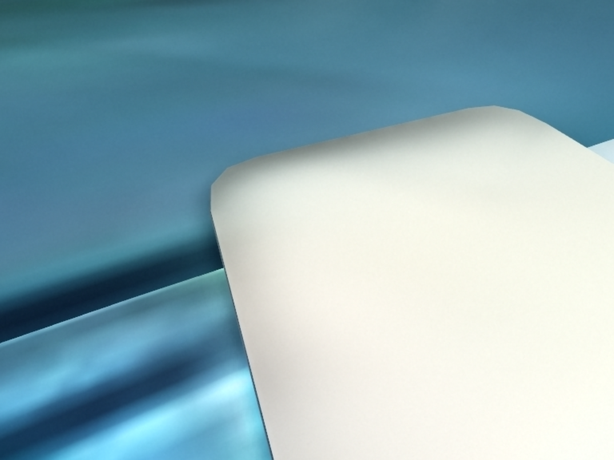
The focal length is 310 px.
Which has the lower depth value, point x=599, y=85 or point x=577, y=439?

point x=577, y=439

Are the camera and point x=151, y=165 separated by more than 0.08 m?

Yes

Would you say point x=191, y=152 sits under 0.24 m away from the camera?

Yes

